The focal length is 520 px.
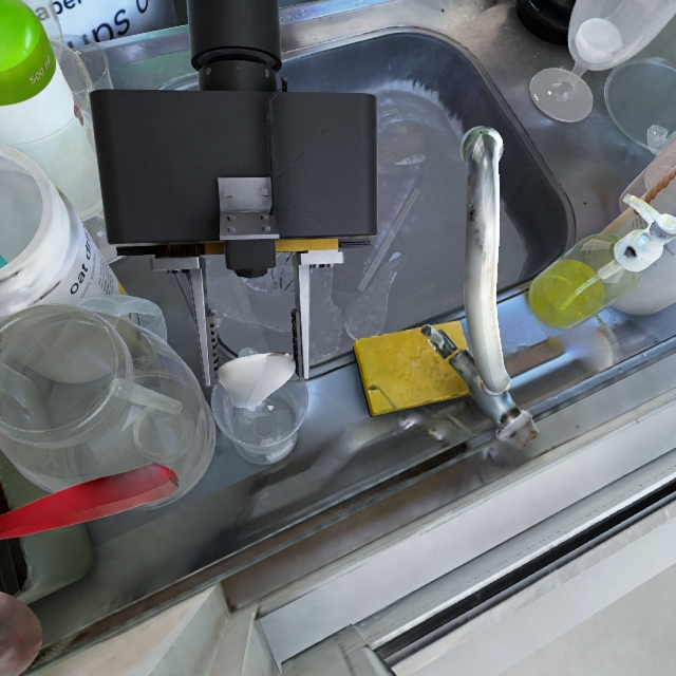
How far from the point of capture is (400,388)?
1.543 feet

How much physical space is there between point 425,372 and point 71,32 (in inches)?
20.80

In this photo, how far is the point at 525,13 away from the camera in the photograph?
2.152 feet

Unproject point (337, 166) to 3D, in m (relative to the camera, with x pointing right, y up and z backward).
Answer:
(0.000, 0.091, -0.276)

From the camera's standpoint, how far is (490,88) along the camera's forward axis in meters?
0.630

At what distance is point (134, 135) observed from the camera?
0.842 ft

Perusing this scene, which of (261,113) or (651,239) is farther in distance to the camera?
(651,239)

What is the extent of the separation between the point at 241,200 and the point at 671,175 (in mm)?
386

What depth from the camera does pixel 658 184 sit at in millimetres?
465

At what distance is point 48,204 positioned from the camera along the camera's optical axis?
29.4cm

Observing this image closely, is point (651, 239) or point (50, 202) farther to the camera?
point (651, 239)

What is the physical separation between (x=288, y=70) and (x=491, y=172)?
45.0 cm

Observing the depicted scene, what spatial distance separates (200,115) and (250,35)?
1.85 inches

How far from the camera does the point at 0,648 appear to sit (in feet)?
0.913

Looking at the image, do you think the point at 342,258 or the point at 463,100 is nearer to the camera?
the point at 342,258

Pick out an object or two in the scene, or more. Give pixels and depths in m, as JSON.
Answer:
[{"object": "red utensil", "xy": [90, 492], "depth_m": 0.278}, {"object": "yellow soap bottle", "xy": [563, 296], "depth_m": 0.483}, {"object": "silver tap", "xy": [481, 299], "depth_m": 0.269}, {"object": "white plastic spoon", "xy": [268, 376], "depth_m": 0.299}]

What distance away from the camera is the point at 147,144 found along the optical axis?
10.16 inches

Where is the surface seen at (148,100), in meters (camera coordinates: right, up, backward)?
(-0.093, 0.116, -0.255)
